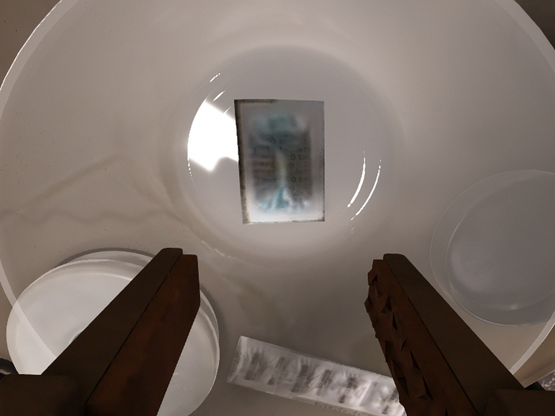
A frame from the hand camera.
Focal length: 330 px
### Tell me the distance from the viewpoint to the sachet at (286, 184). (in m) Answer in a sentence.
Seen from the camera, the sachet at (286, 184) lies at a depth of 0.132 m.

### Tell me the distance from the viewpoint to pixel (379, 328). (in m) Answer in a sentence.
In camera coordinates, pixel (379, 328) has a depth of 0.058 m.

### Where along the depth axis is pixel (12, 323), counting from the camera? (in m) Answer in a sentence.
Pixel (12, 323) lies at roughly 0.151 m from the camera.

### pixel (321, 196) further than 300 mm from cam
no

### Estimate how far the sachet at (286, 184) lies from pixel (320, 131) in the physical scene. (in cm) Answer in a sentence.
The 3D distance between pixel (320, 131) and the sachet at (286, 184) comes to 2.4 cm.

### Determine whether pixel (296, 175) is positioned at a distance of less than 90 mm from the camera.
no

